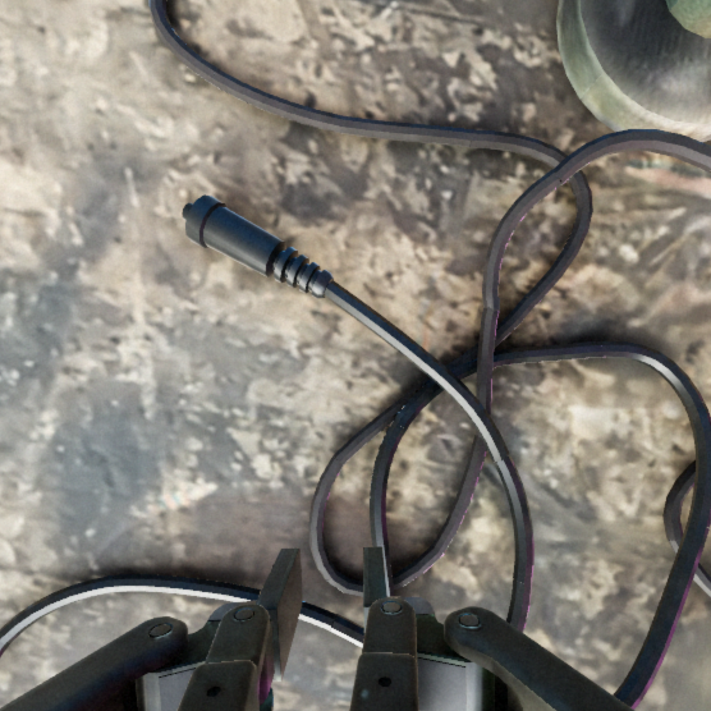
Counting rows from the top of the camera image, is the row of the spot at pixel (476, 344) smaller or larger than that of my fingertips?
Smaller
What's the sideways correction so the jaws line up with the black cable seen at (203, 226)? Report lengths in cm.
Left: 6 centimeters
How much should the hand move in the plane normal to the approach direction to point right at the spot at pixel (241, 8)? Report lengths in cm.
Left: 5 centimeters, up: 24 centimeters
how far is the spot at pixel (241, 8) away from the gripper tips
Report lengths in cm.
25 centimeters
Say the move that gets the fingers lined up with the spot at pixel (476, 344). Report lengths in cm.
Right: 6 centimeters, up: 8 centimeters
